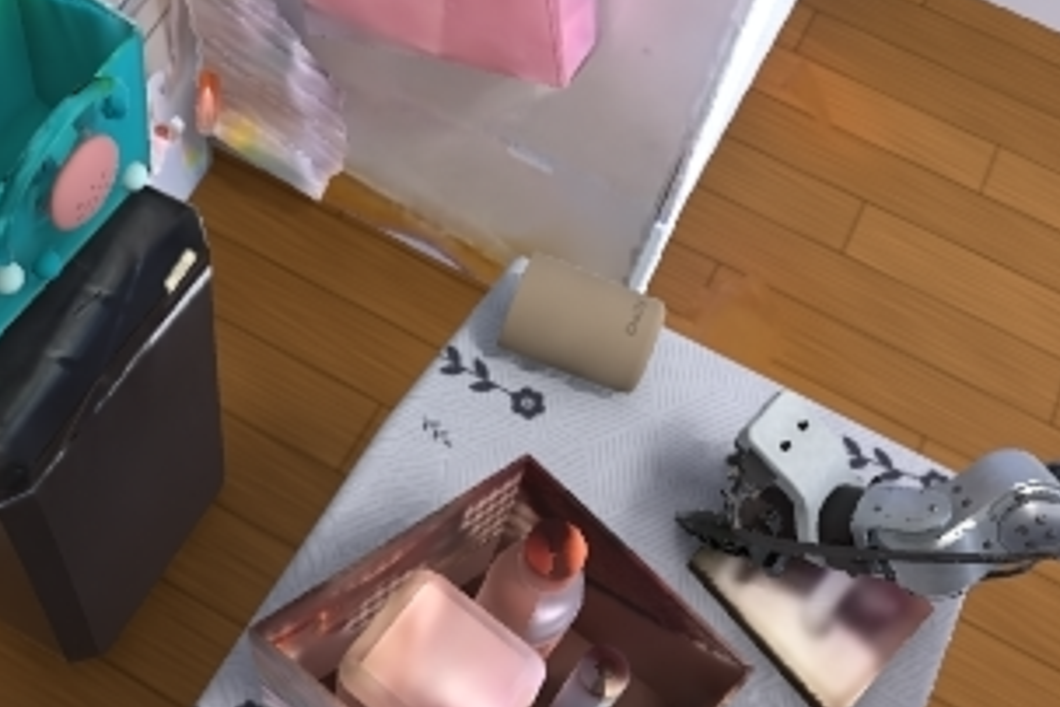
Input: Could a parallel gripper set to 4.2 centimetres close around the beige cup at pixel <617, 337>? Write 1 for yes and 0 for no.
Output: 0
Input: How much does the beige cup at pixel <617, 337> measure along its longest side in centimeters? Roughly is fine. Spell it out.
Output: eleven centimetres
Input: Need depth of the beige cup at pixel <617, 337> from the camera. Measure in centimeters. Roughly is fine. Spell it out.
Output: ninety-three centimetres
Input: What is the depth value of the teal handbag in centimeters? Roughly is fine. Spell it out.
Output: one hundred eighteen centimetres
